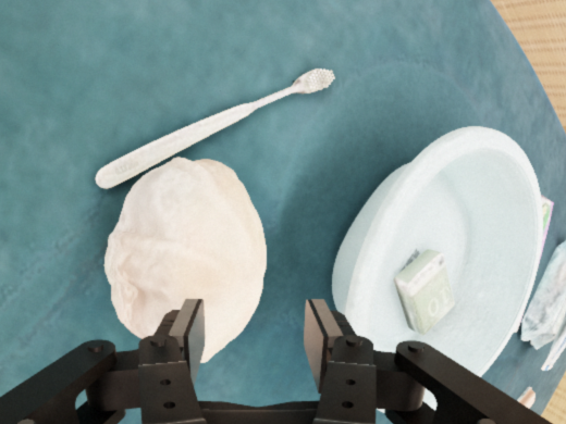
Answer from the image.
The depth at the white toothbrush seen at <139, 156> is 236mm.
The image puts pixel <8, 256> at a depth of 212mm.
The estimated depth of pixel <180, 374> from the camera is 82mm.
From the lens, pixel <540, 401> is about 719mm away.
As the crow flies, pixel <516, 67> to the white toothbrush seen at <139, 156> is 455mm.
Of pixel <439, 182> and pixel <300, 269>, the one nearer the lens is pixel <300, 269>.
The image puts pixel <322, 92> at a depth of 297mm.
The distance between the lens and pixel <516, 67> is 415mm.
